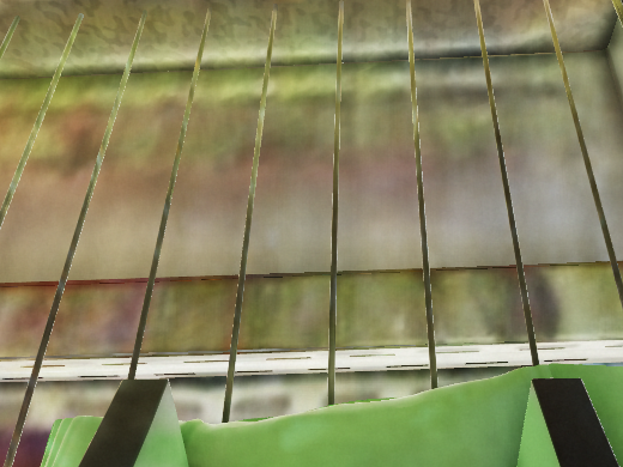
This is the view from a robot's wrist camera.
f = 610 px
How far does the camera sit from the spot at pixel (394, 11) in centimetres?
19.4
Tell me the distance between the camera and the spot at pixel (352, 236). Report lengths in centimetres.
17.5
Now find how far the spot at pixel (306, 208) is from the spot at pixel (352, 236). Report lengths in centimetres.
1.7
